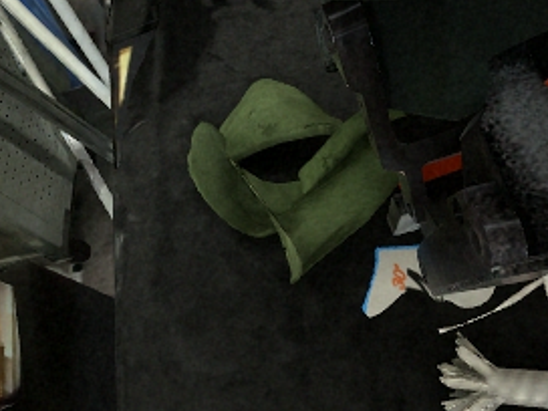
Please tell me the depth of pixel (538, 307) as seen from the camera. A rough figure will do.
Answer: ~18 centimeters
Can you tell how far pixel (357, 321) is from the camera? A rough figure will do.
Answer: ~19 centimeters
Let me check the distance from pixel (192, 121) to pixel (272, 299). A rough figure will do.
Answer: ~12 centimeters
I need to know which is nearer the camera, pixel (432, 101) or pixel (129, 142).
Answer: Pixel (432, 101)
How far are pixel (129, 142) and pixel (357, 321) from each other? A rough figure will do.
Answer: ~17 centimeters
I want to know how far pixel (69, 113) is from pixel (432, 101). A rough figure will do.
Answer: ~106 centimeters
Tell me how far into the scene pixel (69, 113) sits, measured from the camera. A rough figure will do.
Answer: ~99 centimeters
Please compare pixel (272, 299) and pixel (192, 121) and say which is nearer to the camera.
Answer: Pixel (272, 299)
